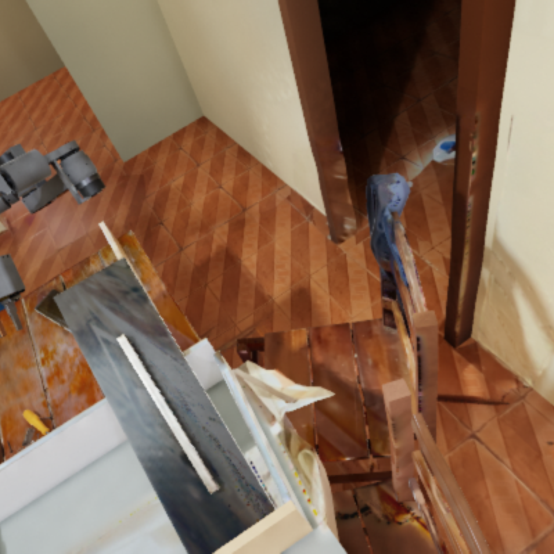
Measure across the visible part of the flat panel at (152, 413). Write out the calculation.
Actual span ≈ 16.5 cm
Edges: (123, 430), (202, 385)
Span in pixels = √((202 - 123)² + (430 - 385)²) = 91 px
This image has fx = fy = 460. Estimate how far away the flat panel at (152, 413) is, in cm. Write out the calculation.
Depth = focal length · actual span / span in pixels = 460 · 16.5 / 91 = 83.4 cm
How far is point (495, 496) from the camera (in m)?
1.410
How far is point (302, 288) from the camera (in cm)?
213.2
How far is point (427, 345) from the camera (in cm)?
74.1
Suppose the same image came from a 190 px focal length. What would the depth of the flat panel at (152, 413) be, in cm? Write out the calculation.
Depth = focal length · actual span / span in pixels = 190 · 16.5 / 91 = 34.5 cm
